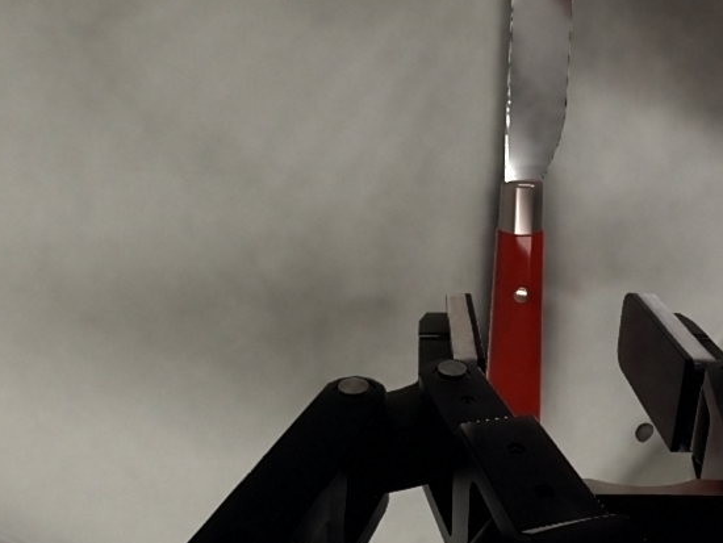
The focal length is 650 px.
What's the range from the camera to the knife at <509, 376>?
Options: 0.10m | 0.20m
0.20m
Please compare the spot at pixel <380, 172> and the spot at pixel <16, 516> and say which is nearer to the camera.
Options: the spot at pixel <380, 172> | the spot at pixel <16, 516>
the spot at pixel <380, 172>
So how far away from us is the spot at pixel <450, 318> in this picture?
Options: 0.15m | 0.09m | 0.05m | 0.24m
0.15m
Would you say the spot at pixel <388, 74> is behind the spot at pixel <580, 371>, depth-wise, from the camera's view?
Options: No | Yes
No
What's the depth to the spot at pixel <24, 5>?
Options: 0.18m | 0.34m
0.18m
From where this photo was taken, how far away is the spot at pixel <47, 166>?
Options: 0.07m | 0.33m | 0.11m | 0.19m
0.19m
